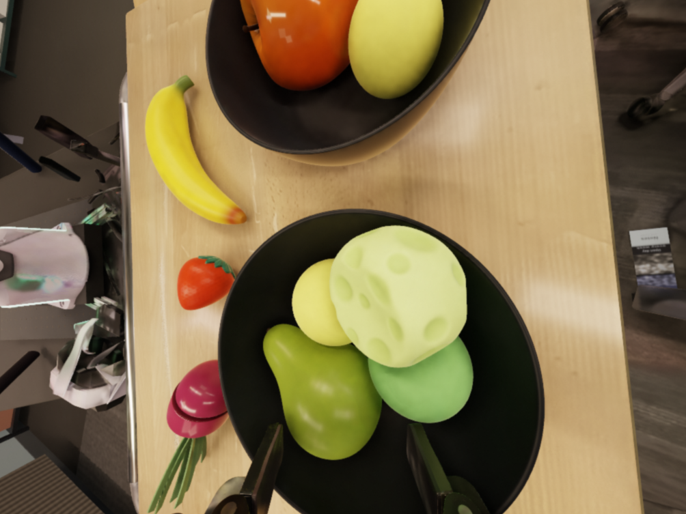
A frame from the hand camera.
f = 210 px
Query: distance camera the pale green ball at (396,308)
(Unit: cm)
Result: around 7.2cm
Query: distance camera the red onion at (186,448)
(Unit: cm)
Result: around 18.5cm
Query: distance camera the yellow banana at (177,143)
(Unit: cm)
Result: around 19.8cm
